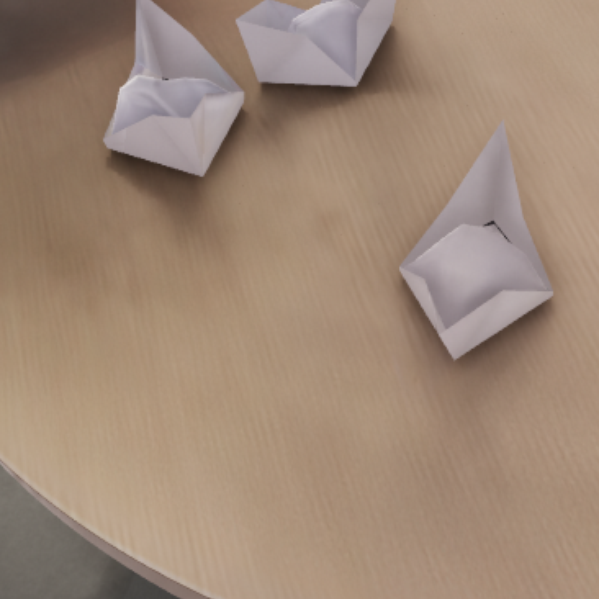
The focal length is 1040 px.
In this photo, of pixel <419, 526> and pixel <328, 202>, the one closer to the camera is pixel <419, 526>.
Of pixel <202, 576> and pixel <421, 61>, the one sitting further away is pixel <421, 61>.
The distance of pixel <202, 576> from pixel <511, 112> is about 26.2 cm.
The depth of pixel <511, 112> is 49.8 cm.
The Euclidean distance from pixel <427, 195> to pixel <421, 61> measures 8.9 cm.
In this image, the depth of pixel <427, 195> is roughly 47.6 cm.
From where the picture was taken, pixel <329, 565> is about 38.1 cm away.
